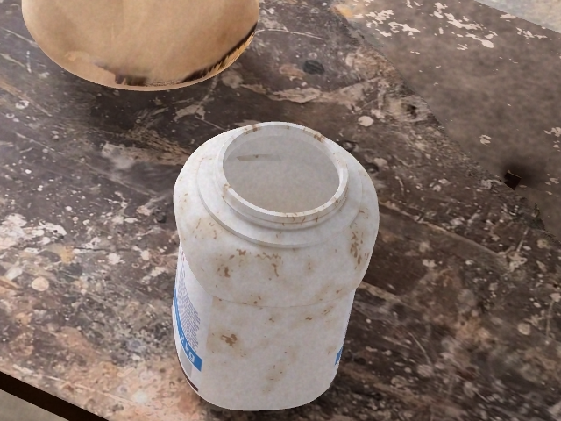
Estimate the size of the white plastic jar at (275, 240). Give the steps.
Actual size: about 19.3 cm
Opposite edges: (273, 409), (277, 122)
Apparent size = sqrt((277 - 273)^2 + (409 - 122)^2) = 287 px
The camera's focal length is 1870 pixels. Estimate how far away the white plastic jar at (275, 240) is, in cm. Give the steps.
Depth = focal length * actual size / apparent size = 1870 * 19.3 / 287 = 125.8 cm
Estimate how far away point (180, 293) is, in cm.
122.8
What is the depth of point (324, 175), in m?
1.24
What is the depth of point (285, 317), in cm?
116.9
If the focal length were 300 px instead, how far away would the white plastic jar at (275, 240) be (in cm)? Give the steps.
Depth = focal length * actual size / apparent size = 300 * 19.3 / 287 = 20.2 cm
